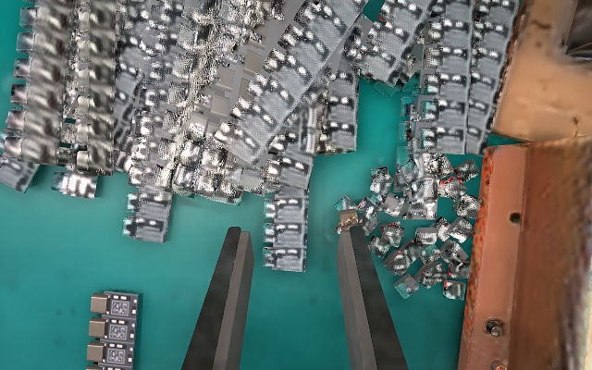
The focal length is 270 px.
What is the distance between the camera and the component strip at [289, 203]? Answer: about 11 centimetres
please estimate depth for the spot at [491, 362] Answer: about 11 centimetres
how far between the component strip at [289, 203] and the small metallic block at [452, 192] Answer: about 7 centimetres
please estimate depth for the small metallic block at [452, 192] Answer: about 11 centimetres
What distance separates the spot at [319, 131] from the camera? Answer: about 11 centimetres
If I drew a straight line from the spot at [319, 131] to the spot at [502, 326], how long would it be? Answer: about 11 centimetres
Estimate how far from the lens the spot at [263, 110] is. Answer: about 10 centimetres
For this image, determine the depth of the spot at [502, 326]. Answer: about 11 centimetres
